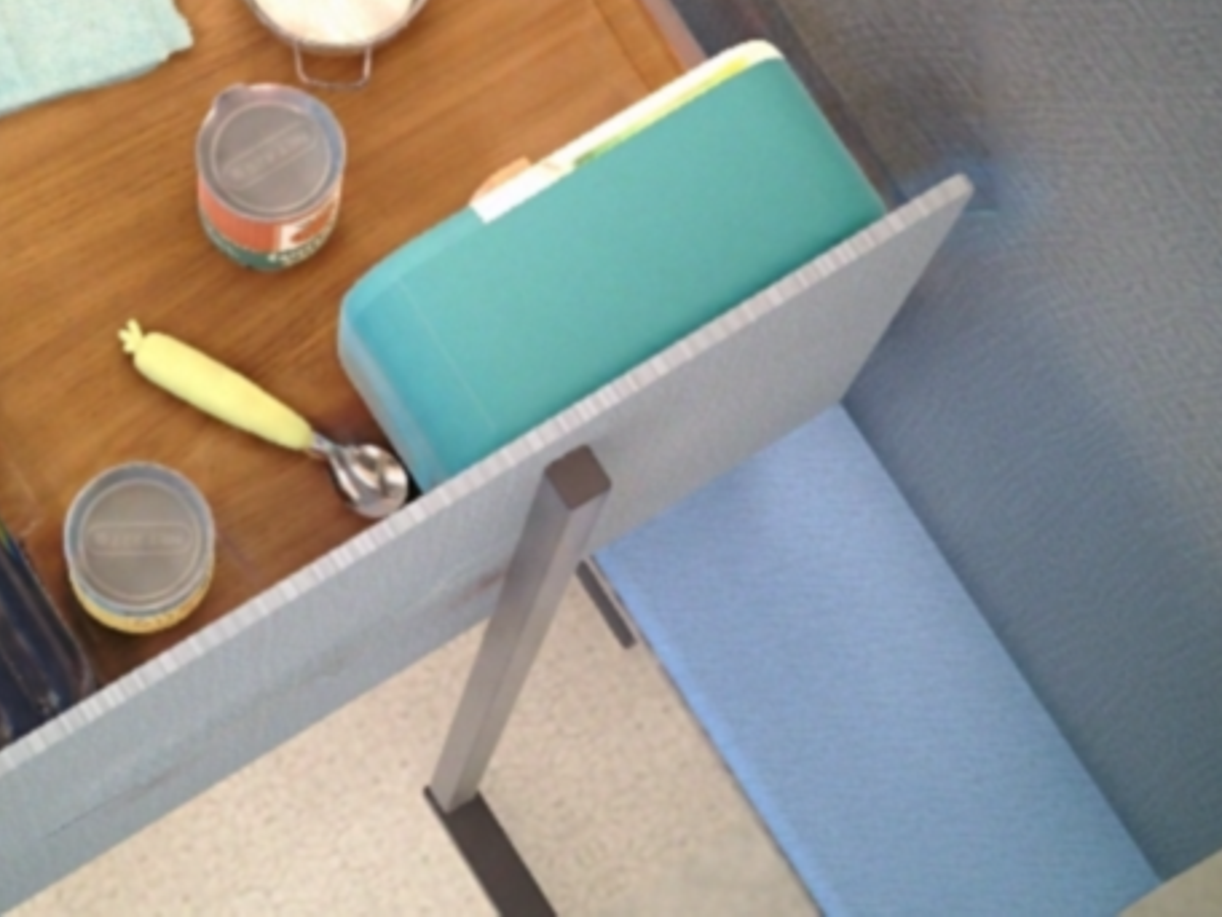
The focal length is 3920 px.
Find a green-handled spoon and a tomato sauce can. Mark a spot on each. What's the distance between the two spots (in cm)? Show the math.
Green-handled spoon: pixel (213, 382), depth ≈ 180.2 cm
Tomato sauce can: pixel (288, 132), depth ≈ 177.4 cm
Difference in the image plane ≈ 11.9 cm
Depth difference = 180.2 - 177.4 = 2.8 cm
Straight-line distance = √(difference in the image plane² + depth difference²) = √(11.9² + 2.8²) = 12.2 cm
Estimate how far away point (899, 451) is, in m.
2.007
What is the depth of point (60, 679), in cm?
173.4
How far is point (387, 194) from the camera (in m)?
1.848
